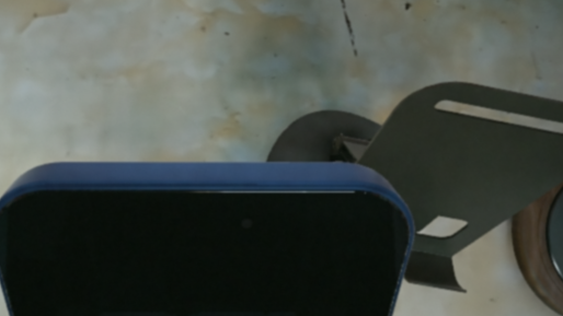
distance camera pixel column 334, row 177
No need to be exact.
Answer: 3 inches
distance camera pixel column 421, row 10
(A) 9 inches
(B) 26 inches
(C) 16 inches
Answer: (A)
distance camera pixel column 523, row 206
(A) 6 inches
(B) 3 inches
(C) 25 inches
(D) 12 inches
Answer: (A)
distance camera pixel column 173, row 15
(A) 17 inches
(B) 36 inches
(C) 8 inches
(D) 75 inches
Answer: (C)
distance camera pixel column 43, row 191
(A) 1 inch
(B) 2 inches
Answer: (B)
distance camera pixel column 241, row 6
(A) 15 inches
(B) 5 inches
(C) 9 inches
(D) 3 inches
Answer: (C)
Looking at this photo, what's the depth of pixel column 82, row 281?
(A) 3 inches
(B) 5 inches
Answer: (A)
